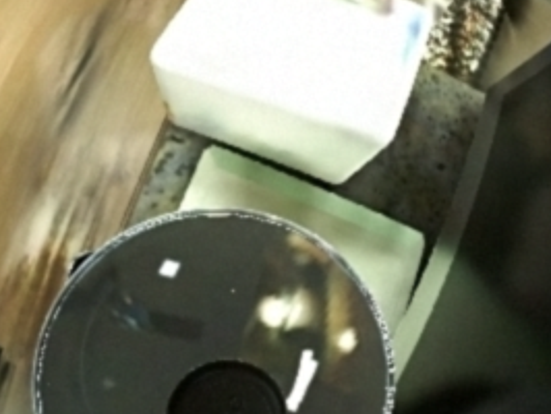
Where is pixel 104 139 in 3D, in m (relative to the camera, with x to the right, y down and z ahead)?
(-0.482, -0.195, 1.192)

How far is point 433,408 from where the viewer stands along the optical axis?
0.240 meters

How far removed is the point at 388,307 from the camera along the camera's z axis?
13.87 inches

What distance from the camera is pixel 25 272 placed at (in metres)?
1.069

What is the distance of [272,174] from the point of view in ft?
1.163

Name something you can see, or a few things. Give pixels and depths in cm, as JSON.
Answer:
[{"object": "clear glass lid", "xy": [226, 328], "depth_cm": 21.3}, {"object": "white container", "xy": [301, 106], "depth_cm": 27.1}]

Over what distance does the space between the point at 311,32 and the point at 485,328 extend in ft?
0.704

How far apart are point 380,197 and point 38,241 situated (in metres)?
1.031

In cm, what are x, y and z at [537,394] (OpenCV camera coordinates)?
(12.7, 8.4, 17.4)

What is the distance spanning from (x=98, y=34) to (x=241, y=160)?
3.819 feet

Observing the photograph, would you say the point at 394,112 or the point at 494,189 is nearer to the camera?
the point at 394,112

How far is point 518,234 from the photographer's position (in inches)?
10.21

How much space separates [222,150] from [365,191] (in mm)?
127

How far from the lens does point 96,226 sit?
44.77 inches

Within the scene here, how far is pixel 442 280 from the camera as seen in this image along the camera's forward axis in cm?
32.3

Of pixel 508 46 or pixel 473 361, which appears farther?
pixel 508 46

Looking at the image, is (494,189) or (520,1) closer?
(494,189)

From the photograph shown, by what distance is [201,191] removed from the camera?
341mm
